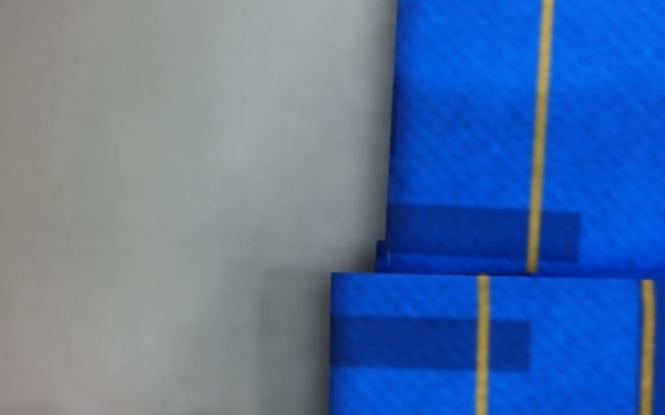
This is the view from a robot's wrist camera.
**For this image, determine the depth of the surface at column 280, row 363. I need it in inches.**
Roughly 7.6 in

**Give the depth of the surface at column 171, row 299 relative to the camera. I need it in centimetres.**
Roughly 19.4 cm

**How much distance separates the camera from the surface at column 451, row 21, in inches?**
Roughly 7.2 in

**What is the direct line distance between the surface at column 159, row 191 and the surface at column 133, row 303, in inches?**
Roughly 1.0 in

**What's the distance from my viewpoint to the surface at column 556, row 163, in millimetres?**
Roughly 183 mm

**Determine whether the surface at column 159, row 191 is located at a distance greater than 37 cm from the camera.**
No

